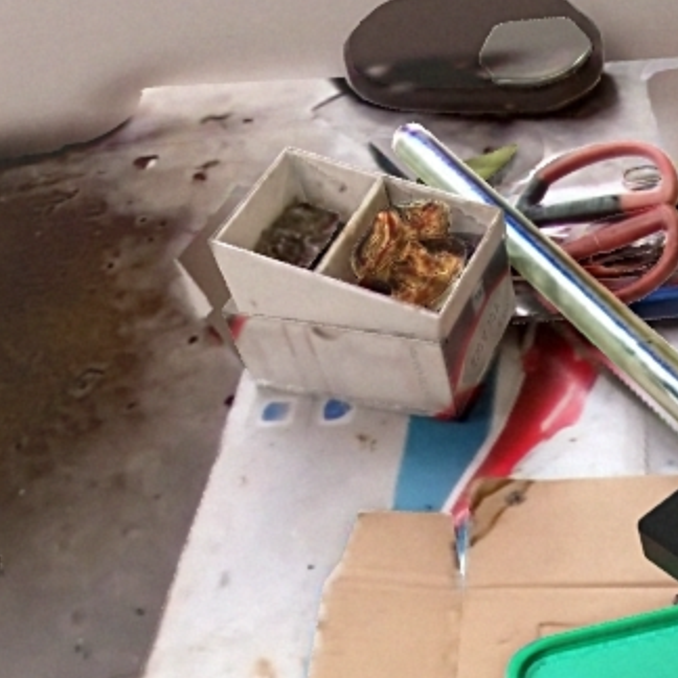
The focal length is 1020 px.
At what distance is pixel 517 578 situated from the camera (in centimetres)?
56.1

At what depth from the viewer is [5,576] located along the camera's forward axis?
0.666m

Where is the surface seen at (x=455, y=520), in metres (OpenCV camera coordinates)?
(0.069, 0.108, 0.603)

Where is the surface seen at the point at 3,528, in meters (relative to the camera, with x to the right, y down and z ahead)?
(-0.234, 0.132, 0.699)

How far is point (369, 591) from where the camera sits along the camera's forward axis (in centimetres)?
57.2

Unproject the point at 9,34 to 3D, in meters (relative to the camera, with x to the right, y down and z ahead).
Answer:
(-0.429, -0.393, 1.339)

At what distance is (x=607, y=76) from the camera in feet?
2.945

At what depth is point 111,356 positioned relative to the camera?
80.4 cm

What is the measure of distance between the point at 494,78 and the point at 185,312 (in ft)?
1.088

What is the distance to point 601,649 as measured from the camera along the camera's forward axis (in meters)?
0.512

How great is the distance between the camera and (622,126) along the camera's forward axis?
0.841 metres

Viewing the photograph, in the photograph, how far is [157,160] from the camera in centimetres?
100.4

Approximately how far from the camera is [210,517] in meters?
0.654
